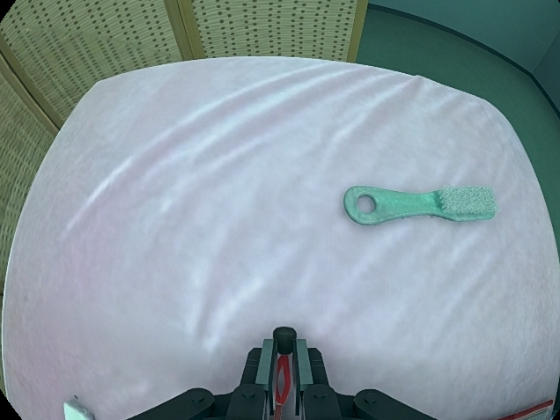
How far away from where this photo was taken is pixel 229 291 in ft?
0.487

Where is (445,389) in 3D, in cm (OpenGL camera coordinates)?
(12.5, -13.9, -10.9)

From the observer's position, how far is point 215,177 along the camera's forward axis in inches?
7.23

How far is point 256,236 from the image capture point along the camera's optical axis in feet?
0.537

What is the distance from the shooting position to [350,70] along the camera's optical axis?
243mm

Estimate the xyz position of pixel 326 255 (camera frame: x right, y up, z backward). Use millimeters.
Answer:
(32, -32, -157)

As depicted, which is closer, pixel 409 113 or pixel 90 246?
pixel 90 246

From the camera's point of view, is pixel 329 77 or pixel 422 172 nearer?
pixel 422 172

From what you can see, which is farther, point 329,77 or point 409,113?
point 329,77

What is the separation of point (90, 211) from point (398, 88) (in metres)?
0.362

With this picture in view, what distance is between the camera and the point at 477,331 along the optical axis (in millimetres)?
125

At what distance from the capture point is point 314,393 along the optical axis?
65 mm

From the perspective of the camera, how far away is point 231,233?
0.165 meters

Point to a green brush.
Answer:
[439, 204]

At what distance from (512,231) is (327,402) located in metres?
0.249

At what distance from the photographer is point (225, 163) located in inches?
7.44

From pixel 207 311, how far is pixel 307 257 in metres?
0.078

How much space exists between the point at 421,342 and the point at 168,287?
7.33 inches
